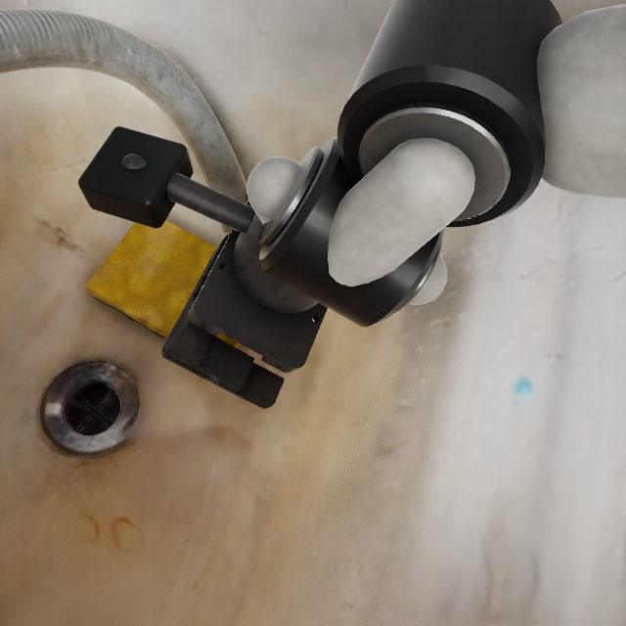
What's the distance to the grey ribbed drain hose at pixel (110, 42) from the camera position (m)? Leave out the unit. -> 0.314
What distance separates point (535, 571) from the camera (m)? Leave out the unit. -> 0.188
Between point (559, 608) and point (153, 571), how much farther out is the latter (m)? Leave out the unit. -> 0.189
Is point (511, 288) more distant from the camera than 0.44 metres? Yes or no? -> no
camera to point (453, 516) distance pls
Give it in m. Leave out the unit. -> 0.201
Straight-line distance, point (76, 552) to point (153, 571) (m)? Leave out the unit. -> 0.048
